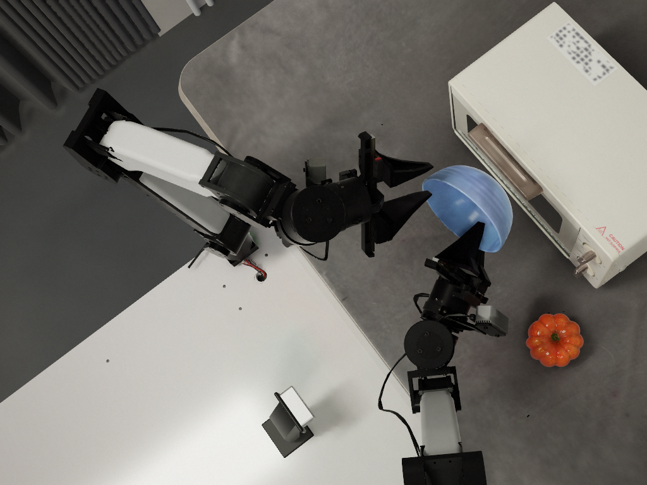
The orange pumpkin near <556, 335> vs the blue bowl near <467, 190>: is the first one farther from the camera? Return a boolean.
True
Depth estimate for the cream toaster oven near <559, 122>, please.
1.1 m
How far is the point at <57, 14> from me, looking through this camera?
2.1 m
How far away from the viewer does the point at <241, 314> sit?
1.3 m
